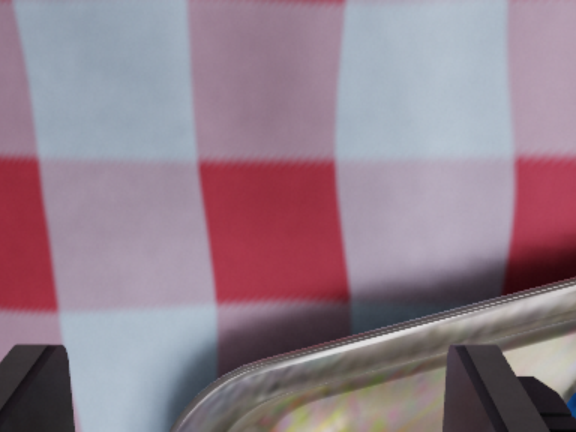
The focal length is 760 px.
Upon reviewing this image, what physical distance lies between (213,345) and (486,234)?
0.084m

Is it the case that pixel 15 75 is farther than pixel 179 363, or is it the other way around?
pixel 179 363

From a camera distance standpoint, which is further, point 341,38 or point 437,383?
point 437,383

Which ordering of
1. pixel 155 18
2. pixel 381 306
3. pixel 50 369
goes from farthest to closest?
pixel 381 306 > pixel 155 18 > pixel 50 369

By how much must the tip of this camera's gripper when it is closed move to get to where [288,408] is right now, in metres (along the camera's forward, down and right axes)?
(0.107, 0.028, 0.005)

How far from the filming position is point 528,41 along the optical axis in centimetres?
19.7

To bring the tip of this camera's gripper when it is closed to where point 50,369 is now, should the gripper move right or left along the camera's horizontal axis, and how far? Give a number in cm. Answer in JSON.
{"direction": "left", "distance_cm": 3.0}

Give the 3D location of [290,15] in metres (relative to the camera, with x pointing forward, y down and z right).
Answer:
(0.196, -0.052, 0.001)

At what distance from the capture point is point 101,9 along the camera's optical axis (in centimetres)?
19.7

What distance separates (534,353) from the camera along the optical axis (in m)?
0.221

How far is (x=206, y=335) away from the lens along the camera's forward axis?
222 mm

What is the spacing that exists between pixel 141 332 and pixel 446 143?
0.333ft

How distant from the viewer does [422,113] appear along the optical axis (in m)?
0.203

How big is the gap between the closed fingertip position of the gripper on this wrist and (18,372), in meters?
0.036

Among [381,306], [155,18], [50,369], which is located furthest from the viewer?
[381,306]

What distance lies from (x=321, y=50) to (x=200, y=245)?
2.49 inches

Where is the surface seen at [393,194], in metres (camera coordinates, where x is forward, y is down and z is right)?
(0.209, -0.006, 0.029)

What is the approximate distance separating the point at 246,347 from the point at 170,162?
0.058 metres

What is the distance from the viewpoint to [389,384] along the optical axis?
22.4 centimetres

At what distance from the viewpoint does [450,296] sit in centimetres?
21.7

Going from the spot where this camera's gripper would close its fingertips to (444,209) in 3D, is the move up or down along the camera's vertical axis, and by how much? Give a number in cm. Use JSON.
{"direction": "up", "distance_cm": 3.1}

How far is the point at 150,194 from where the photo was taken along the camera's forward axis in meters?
0.210

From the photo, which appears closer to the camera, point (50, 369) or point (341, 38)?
point (50, 369)

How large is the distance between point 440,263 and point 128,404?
10.1 cm

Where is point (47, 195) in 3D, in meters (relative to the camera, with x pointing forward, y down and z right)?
(0.211, -0.006, -0.066)

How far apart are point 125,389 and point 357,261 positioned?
0.079 metres

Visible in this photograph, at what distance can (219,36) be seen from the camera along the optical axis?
0.650ft
